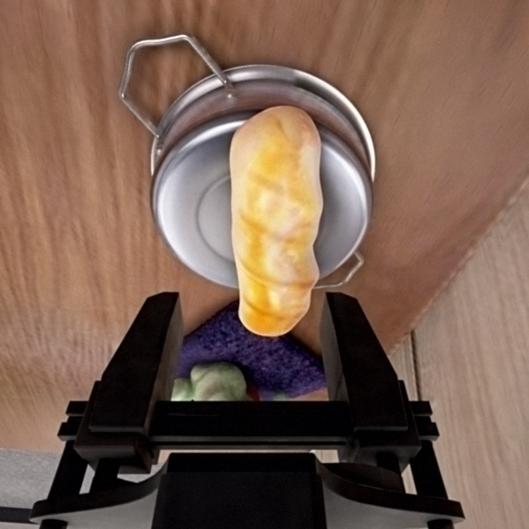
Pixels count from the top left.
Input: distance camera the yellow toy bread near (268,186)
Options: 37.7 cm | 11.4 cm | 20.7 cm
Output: 11.4 cm
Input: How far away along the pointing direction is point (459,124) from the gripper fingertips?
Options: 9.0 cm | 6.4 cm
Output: 6.4 cm
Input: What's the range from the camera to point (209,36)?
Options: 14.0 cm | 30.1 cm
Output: 14.0 cm
